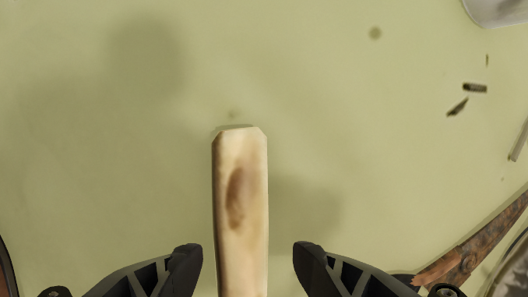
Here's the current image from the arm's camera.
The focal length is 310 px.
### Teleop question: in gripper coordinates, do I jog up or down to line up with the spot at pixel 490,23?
up

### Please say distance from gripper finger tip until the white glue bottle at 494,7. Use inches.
around 6.9in

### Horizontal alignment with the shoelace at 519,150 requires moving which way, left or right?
right

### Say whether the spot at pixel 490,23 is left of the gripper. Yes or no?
no

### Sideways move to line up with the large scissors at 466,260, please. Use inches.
right by 5.1in

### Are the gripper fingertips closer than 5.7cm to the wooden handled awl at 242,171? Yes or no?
yes

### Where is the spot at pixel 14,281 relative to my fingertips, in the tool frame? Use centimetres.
left by 13.4cm, down by 2.8cm, forward by 0.8cm

